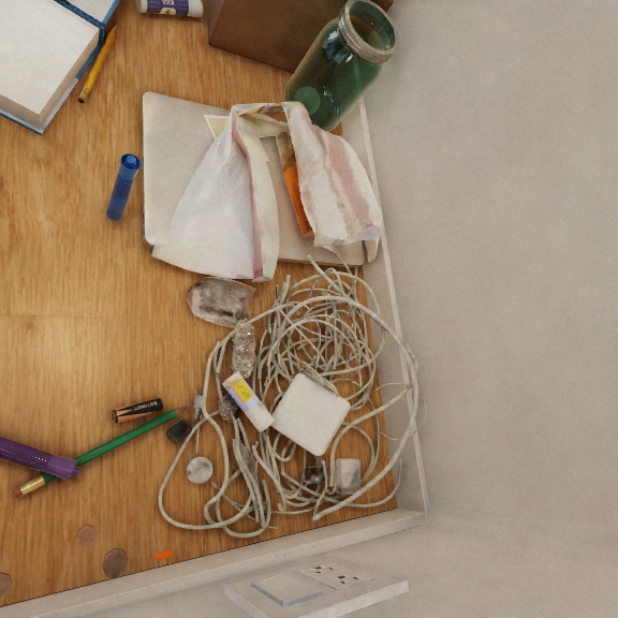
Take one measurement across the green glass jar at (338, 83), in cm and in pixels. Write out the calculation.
Physical span ≈ 9.7 cm
Edges: (305, 54), (358, 100)
Span in the image = √((358 − 305)² + (100 − 54)²) = 70 px
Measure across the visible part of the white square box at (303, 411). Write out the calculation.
Physical span ≈ 7.3 cm
Edges: (282, 398), (336, 431)
Span in the image = √((336 − 282)² + (431 − 398)²) = 63 px
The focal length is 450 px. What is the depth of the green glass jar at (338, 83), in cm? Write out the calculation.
Distance from the camera = focal length × physical span ÷ span in the image = 450 × 9.7 ÷ 70 = 62.4 cm
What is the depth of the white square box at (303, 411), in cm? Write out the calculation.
Distance from the camera = focal length × physical span ÷ span in the image = 450 × 7.3 ÷ 63 = 52.1 cm
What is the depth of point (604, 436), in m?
0.389
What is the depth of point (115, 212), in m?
0.512
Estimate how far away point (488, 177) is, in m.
0.502
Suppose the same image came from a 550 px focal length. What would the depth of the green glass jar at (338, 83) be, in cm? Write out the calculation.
Distance from the camera = focal length × physical span ÷ span in the image = 550 × 9.7 ÷ 70 = 76.2 cm
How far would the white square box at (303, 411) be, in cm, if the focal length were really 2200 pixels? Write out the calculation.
Distance from the camera = focal length × physical span ÷ span in the image = 2200 × 7.3 ÷ 63 = 254.9 cm
